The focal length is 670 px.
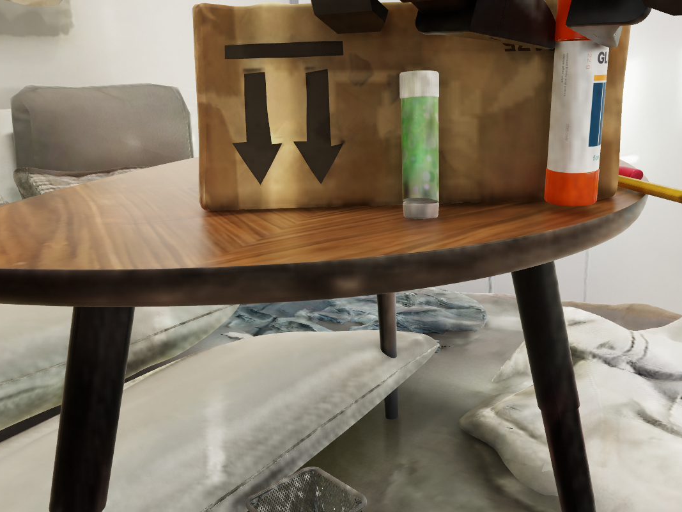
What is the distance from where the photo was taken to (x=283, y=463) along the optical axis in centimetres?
79.0

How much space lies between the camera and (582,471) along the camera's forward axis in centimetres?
49.9

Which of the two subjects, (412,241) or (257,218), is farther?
(257,218)

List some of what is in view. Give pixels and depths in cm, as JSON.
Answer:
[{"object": "glue stick", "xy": [587, 81], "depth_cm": 31.9}, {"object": "green tube", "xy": [424, 155], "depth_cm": 32.9}, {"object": "yellow pencil", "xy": [623, 180], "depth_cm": 39.8}]

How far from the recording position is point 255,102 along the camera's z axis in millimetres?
355

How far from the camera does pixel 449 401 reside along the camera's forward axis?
111.3 centimetres

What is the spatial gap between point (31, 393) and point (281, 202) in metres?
0.580

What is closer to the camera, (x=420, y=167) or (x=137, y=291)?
(x=137, y=291)

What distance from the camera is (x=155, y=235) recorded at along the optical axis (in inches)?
12.65

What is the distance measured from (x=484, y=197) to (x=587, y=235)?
0.064 m

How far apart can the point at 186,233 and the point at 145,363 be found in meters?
0.712

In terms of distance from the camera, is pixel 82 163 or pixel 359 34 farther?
pixel 82 163

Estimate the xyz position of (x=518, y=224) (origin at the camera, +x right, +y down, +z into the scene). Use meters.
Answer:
(0.084, -0.015, 0.319)

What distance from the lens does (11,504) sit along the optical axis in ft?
2.028

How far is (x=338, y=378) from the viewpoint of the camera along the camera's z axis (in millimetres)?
911

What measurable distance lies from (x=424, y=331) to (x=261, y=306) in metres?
0.395

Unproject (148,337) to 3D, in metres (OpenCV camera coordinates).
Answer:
(-0.281, 0.119, 0.974)

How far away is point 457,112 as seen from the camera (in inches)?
14.00
